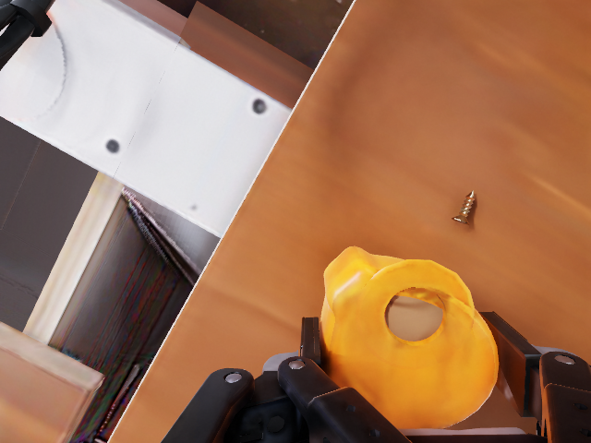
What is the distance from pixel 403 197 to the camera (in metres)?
0.180

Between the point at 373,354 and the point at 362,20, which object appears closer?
the point at 373,354

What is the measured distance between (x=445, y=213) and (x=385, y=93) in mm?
63

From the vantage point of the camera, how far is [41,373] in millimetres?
222

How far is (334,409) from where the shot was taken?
86 millimetres

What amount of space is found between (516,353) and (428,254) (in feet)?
0.222

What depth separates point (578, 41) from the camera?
0.165 m

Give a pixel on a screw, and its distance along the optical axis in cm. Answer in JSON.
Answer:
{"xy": [466, 204], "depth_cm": 17.6}

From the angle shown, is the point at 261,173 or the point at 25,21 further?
the point at 261,173

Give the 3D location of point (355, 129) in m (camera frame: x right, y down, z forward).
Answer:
(0.028, -0.043, 0.176)

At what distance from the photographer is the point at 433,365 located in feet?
0.431

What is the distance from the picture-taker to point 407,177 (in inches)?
7.04

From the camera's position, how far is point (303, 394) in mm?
99

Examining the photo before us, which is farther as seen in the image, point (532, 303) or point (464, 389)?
point (532, 303)

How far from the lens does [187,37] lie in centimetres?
21.1

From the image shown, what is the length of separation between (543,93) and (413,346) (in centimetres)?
12.8

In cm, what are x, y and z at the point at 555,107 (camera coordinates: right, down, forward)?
(11.7, -5.1, 17.0)

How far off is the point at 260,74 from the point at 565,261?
183mm
